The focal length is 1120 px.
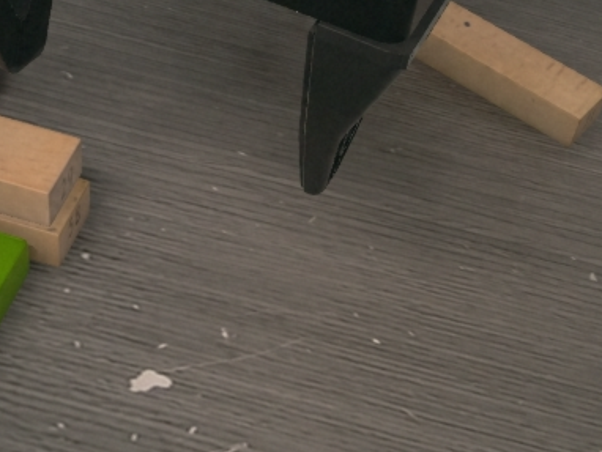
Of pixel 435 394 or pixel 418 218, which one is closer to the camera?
pixel 435 394

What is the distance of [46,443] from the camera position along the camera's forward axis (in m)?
0.300

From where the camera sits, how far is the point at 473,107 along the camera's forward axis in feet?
1.374

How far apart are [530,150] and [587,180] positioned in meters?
0.023

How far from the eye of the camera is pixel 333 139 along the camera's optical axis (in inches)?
10.54

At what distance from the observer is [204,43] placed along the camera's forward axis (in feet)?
1.385

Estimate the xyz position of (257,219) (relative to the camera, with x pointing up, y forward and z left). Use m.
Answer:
(0.002, 0.365, 0.014)

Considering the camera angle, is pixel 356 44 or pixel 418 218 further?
pixel 418 218

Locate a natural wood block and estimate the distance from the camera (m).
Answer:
(527, 95), 0.410 m

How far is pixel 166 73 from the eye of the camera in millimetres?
407

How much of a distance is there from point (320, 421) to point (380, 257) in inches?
2.63

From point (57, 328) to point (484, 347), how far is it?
127 millimetres

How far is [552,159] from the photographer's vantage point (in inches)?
15.95

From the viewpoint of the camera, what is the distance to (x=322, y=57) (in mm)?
238

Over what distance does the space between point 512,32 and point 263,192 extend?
0.478 feet

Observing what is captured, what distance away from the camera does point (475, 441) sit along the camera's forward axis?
31.7 cm

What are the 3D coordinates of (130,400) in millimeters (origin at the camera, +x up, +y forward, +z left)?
(-48, 312, 47)
